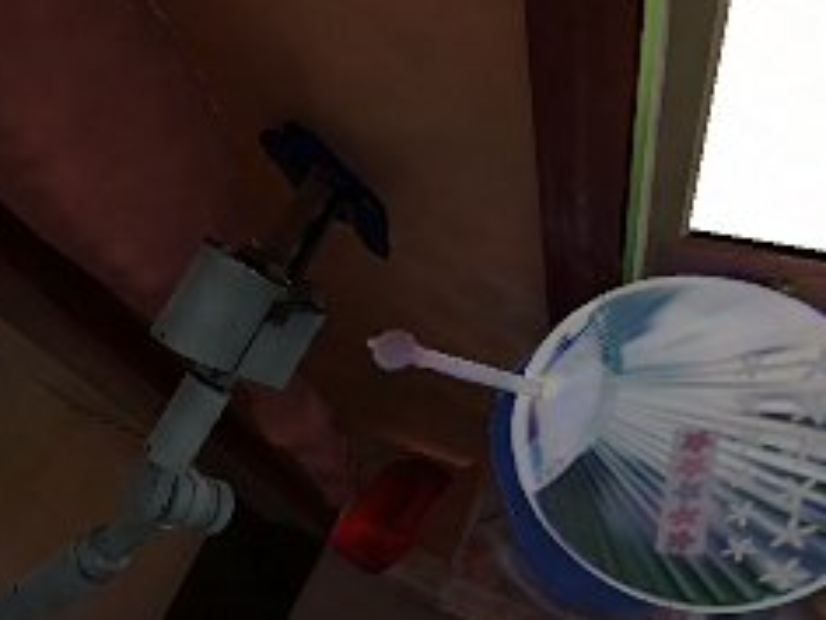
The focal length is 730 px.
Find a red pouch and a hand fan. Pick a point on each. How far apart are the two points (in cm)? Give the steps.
Red pouch: pixel (372, 516), depth: about 121.2 cm
Hand fan: pixel (649, 432), depth: about 56.9 cm
Gap across the image: about 26.3 cm
Depth gap = 121.2 - 56.9 = 64.3 cm
Straight-line distance = sqrt(gap across the image^2 + depth gap^2) = sqrt(26.3^2 + 64.3^2) = 69.5 cm
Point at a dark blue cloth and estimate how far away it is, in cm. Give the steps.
Pixel: (313, 148)
Edges: (273, 129), (391, 248)
Size in pixels = sqrt((391 - 273)^2 + (248 - 129)^2) = 168 px
Physical size: about 14.9 cm
Distance = focal length * physical size / size in pixels = 730 * 14.9 / 168 = 64.7 cm
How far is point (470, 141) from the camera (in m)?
0.576
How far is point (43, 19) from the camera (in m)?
0.450
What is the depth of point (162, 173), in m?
0.591
